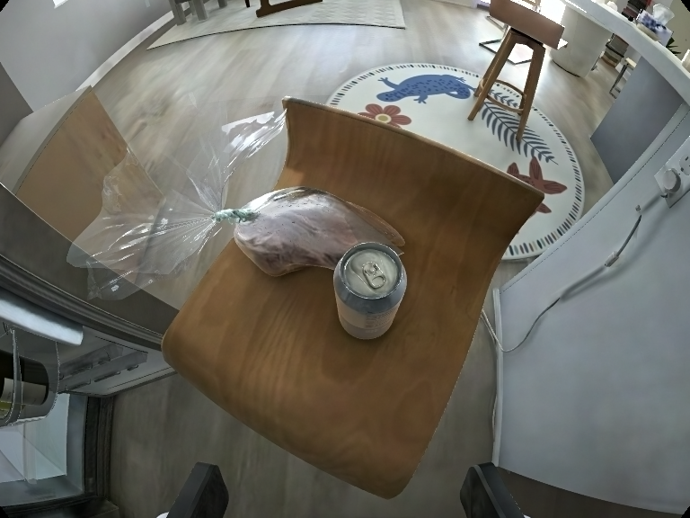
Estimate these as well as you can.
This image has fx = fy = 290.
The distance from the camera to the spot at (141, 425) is 0.751 meters.
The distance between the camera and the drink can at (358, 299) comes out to 0.237 meters.
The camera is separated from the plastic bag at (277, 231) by 0.297 meters.
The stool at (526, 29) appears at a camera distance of 0.795 meters.
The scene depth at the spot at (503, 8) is 0.786 meters.
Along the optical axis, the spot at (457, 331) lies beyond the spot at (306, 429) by 0.049 meters.
